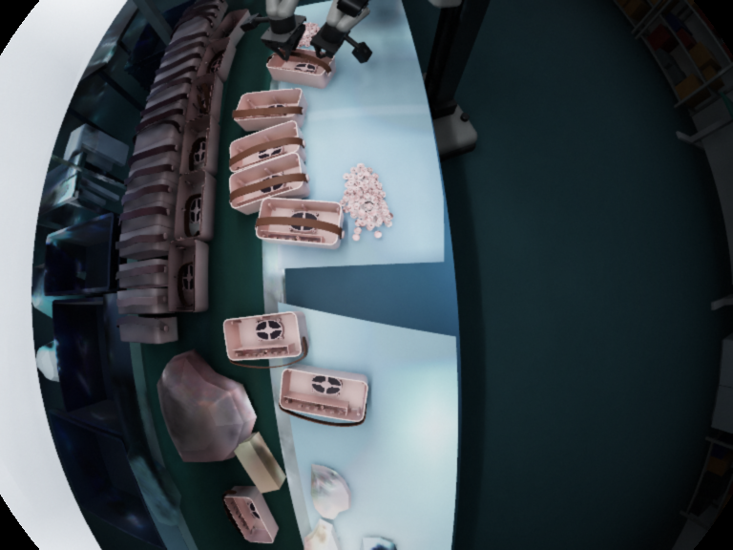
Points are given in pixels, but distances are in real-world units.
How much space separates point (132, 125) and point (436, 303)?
93.37 inches

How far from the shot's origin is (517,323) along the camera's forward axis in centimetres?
131.7

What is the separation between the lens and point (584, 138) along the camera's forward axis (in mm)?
1403

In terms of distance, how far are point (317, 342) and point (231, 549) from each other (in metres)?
0.805

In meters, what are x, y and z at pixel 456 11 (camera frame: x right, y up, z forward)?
(0.277, 0.807, 0.618)

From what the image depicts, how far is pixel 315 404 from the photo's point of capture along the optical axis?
56.6 centimetres

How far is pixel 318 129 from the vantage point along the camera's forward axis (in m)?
0.643

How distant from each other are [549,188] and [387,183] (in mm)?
1259

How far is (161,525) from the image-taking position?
591 mm

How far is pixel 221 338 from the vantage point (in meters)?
0.629

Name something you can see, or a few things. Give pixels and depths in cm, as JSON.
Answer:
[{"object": "plastic bag", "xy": [219, 407], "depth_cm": 52.8}, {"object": "pink box", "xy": [337, 387], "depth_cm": 57.5}]

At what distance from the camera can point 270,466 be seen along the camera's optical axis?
0.561 meters

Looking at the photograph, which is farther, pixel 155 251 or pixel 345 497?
pixel 155 251

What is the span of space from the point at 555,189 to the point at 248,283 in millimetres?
1608

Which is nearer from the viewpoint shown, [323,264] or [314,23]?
[323,264]

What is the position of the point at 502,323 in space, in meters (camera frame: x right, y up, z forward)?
(0.664, -0.235, 1.319)

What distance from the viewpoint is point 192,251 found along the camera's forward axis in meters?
0.647

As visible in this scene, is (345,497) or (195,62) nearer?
(345,497)
